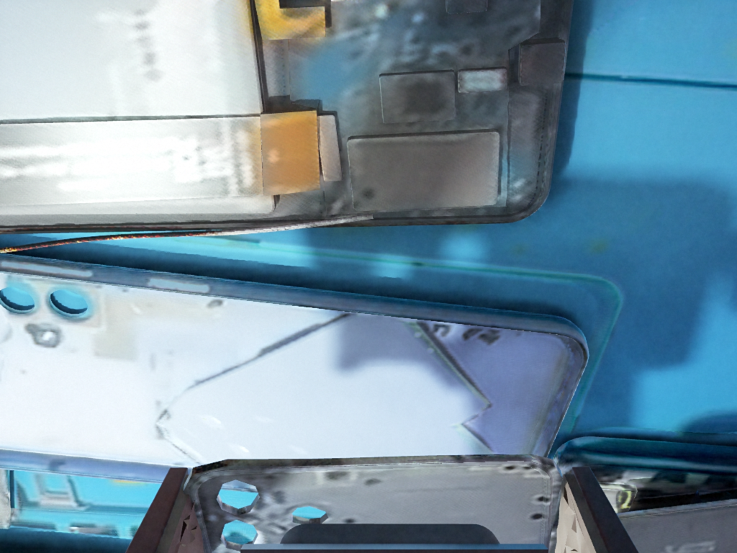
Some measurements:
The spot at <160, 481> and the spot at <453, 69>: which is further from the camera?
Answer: The spot at <160, 481>
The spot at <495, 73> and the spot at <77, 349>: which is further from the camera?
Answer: The spot at <77, 349>
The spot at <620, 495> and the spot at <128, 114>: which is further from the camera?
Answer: The spot at <620, 495>
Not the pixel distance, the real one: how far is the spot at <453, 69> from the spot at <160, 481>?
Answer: 148 millimetres
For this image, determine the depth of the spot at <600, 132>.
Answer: 164 millimetres
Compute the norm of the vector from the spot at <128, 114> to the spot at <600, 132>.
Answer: 93 millimetres
